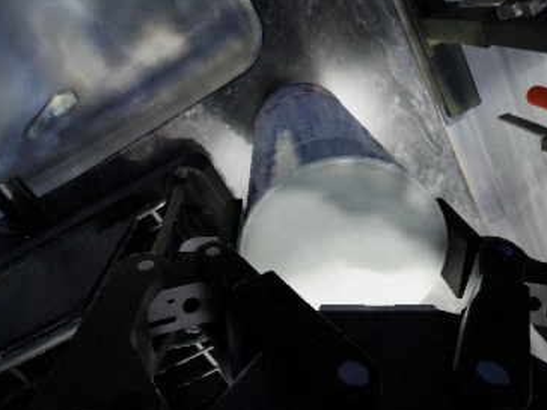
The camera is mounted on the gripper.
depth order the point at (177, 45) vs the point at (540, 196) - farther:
point at (540, 196)
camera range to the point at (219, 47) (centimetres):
40.9
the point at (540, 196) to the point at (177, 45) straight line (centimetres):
139.7
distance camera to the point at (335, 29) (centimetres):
27.7
